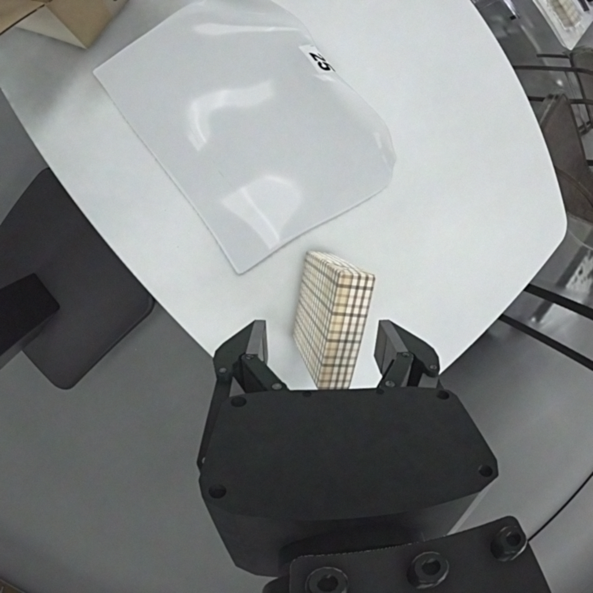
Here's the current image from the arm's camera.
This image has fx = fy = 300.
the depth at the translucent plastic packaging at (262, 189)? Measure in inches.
11.0
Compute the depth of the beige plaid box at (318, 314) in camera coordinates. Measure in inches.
10.1
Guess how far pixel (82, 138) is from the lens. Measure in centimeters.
22.5
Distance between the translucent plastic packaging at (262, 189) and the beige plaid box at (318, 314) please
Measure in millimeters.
131
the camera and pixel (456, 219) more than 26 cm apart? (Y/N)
Y
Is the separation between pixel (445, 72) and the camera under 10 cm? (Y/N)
N
